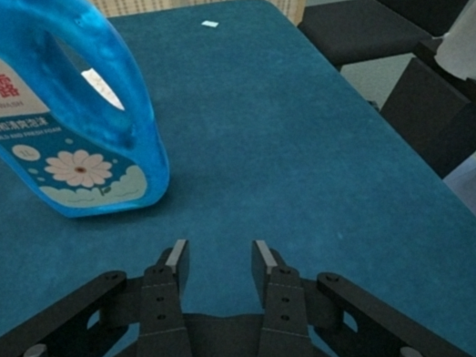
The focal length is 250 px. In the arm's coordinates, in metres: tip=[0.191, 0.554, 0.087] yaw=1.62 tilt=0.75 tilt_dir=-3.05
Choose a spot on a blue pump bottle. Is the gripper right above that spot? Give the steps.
Blue pump bottle: at (14, 43)
Where the gripper would land: (224, 296)
Gap right in the picture ≈ -0.117 m
Gap up in the picture ≈ 0.100 m
Picture right, in the arm's axes = (cos(yaw), sin(yaw)) = (cos(1.62), sin(1.62)) = (-0.049, 0.999)
Picture up, in the arm's axes = (-sin(yaw), cos(yaw)) = (-0.999, -0.049)
Move = gap right · picture right + gap up · picture up = -0.117 · (-0.049, 0.999) + 0.100 · (-0.999, -0.049) = (-0.094, -0.122) m
Target = tip + move = (0.191, 0.554) + (-0.094, -0.122) = (0.097, 0.432) m
Length of the move = √((-0.094)² + (-0.122)²) = 0.154 m
Lined up (within 0.02 m)? 0.154 ≥ 0.02, so no
